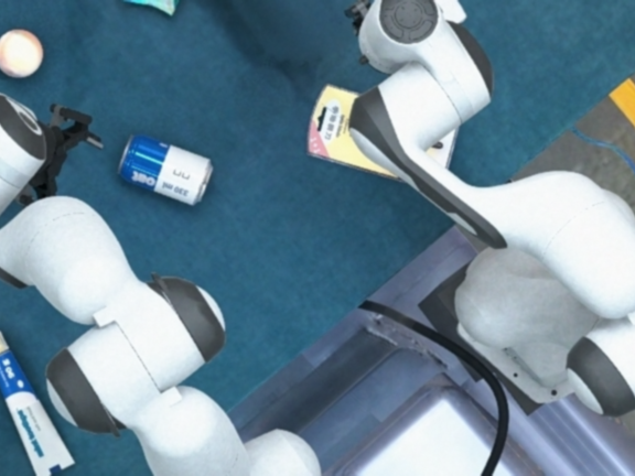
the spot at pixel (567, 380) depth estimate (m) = 4.58
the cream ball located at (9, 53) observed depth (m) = 4.53
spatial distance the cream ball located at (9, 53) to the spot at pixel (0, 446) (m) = 0.52
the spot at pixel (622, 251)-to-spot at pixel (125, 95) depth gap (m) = 0.71
